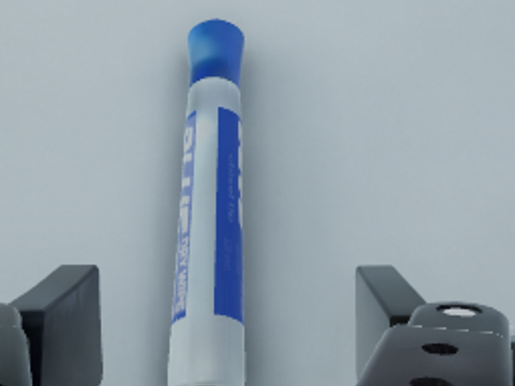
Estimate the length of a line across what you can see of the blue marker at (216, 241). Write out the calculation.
Actual span ≈ 1.7 cm
Opposite edges: (177, 241), (241, 241)
Span in pixels = 241 − 177 = 64 px
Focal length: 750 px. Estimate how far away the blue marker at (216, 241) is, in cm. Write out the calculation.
Depth = focal length × actual span ÷ span in pixels = 750 × 1.7 ÷ 64 = 19.9 cm
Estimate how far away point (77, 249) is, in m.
0.209
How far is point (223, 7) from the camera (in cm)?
27.3
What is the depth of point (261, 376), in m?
0.186
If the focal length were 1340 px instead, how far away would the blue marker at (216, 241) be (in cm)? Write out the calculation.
Depth = focal length × actual span ÷ span in pixels = 1340 × 1.7 ÷ 64 = 35.6 cm
